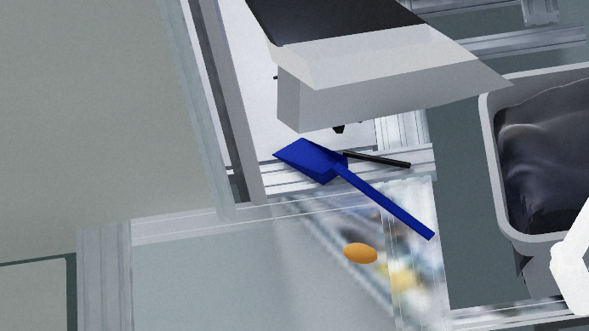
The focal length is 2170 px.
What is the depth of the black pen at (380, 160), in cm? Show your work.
True size ≈ 12.0 cm
Opposite edges: (343, 153), (411, 166)
Size in pixels = √((411 − 343)² + (166 − 153)²) = 69 px
Distance = focal length × true size / size in pixels = 2170 × 12.0 / 69 = 377.4 cm
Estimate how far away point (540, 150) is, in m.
3.61
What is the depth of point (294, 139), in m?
3.70
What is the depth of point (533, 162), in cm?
358.7
